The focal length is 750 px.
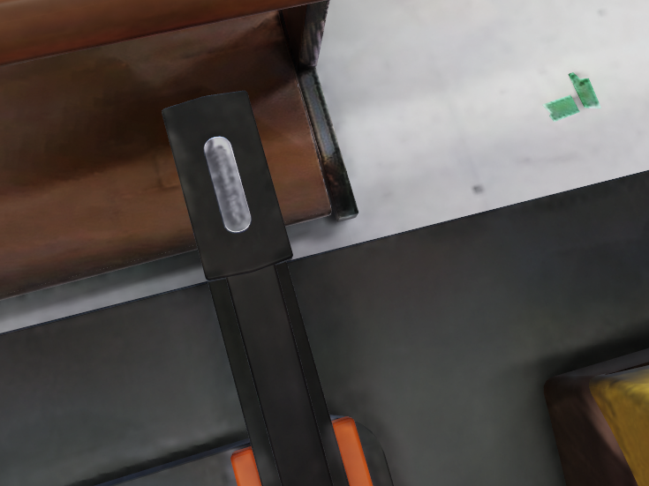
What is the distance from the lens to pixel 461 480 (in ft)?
0.584

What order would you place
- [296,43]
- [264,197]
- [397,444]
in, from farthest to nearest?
[296,43], [397,444], [264,197]

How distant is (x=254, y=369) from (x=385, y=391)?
5.1 centimetres

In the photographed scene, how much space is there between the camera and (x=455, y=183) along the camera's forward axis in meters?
0.966

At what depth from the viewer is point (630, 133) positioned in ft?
3.281

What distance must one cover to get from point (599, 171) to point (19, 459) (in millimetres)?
936

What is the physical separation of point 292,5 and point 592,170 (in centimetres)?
86.0

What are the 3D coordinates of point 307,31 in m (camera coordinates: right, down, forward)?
(-0.018, -0.229, 0.812)

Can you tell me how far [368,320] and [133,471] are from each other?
0.064 m

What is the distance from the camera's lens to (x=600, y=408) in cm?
15.4

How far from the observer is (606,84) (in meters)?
1.009

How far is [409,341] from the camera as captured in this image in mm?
182

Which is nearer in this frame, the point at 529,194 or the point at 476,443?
the point at 476,443

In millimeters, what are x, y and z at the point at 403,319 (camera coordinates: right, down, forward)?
(19, 19, 183)

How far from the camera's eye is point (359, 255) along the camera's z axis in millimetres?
185

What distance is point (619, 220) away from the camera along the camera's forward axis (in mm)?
193

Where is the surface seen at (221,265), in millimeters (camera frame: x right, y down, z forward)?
(-19, 4, 137)

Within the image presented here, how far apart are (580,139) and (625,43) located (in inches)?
6.29

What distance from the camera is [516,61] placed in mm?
1003

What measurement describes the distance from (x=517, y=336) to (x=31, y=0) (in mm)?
144

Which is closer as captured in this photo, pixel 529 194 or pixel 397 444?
pixel 397 444

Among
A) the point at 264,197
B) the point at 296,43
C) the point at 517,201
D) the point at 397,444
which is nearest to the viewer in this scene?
the point at 264,197

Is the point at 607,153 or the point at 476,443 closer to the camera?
the point at 476,443
